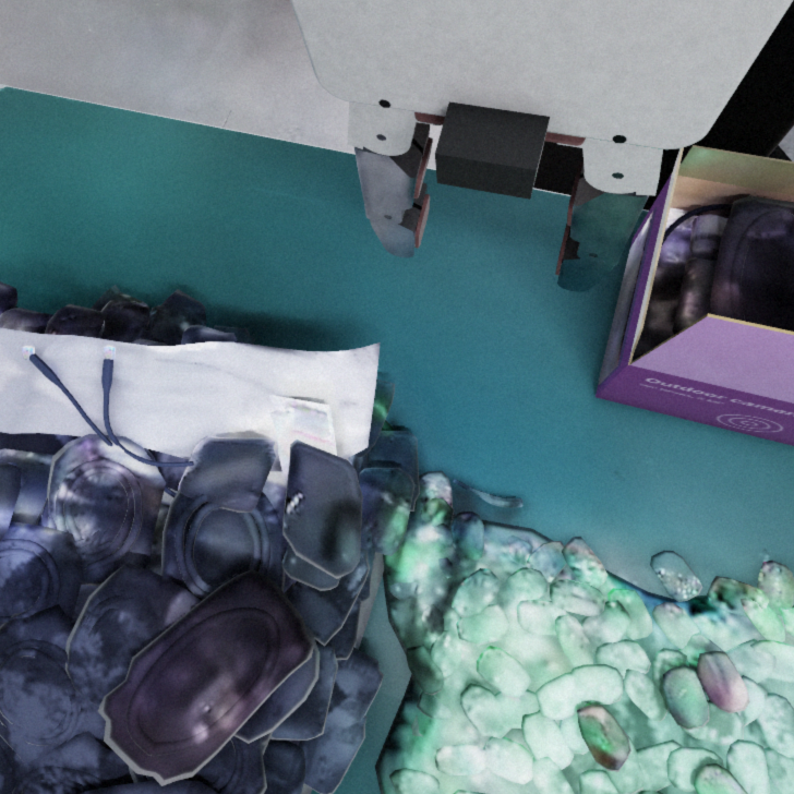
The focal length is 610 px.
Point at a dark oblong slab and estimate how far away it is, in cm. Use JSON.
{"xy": [247, 648], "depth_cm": 40.3}
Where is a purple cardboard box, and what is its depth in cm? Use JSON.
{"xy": [782, 374], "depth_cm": 38.1}
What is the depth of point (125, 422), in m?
0.473
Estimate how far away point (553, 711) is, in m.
0.476
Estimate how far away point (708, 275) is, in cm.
48.1
